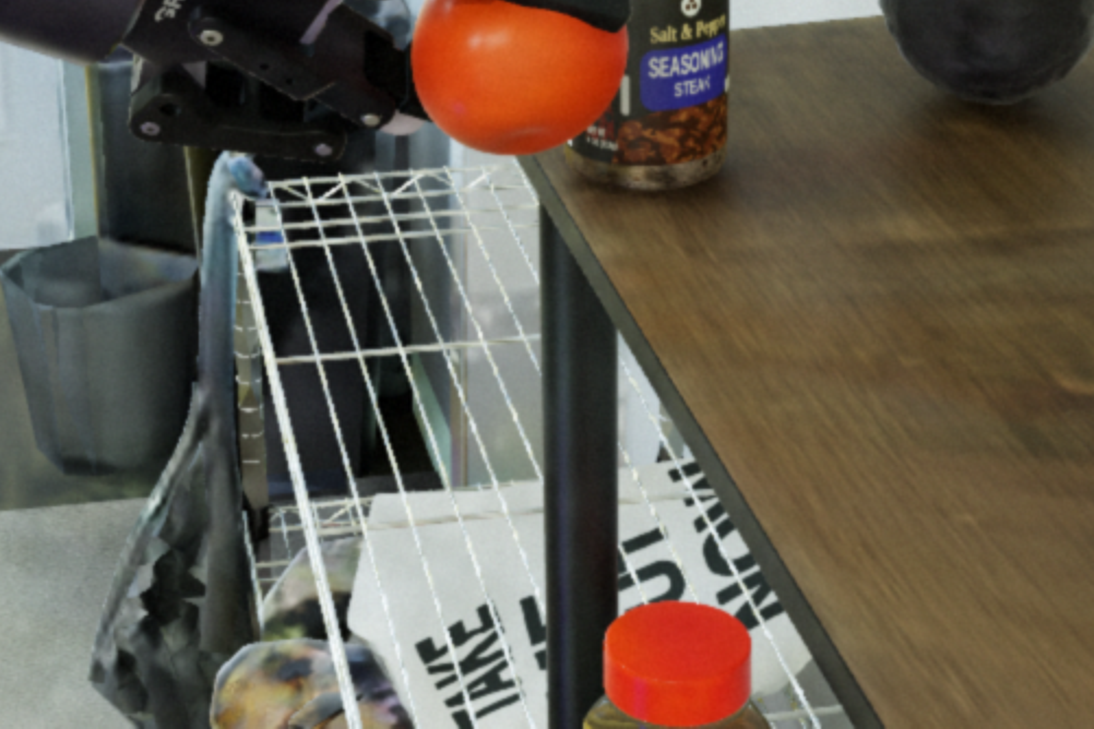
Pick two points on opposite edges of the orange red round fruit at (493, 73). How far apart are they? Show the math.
Actual size ≈ 5.5 cm
Opposite edges: (410, 53), (611, 102)
Size in pixels = √((611 - 410)² + (102 - 53)²) = 207 px
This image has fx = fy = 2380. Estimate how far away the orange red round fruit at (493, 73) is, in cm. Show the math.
Distance from the camera = focal length · actual size / size in pixels = 2380 · 5.5 / 207 = 63.2 cm
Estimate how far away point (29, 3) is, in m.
0.562
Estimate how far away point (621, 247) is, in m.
0.720
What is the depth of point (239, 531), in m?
2.074
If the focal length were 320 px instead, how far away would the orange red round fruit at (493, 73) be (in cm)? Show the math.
Distance from the camera = focal length · actual size / size in pixels = 320 · 5.5 / 207 = 8.5 cm
